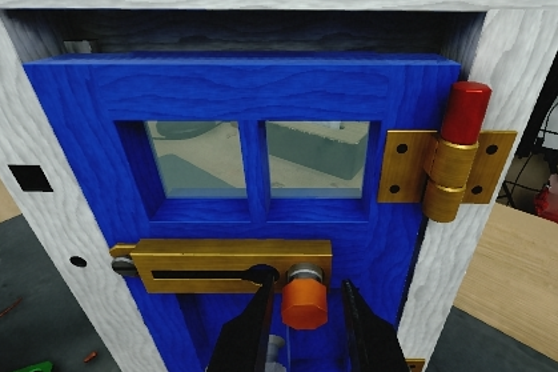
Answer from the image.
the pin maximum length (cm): 2
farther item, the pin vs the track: track
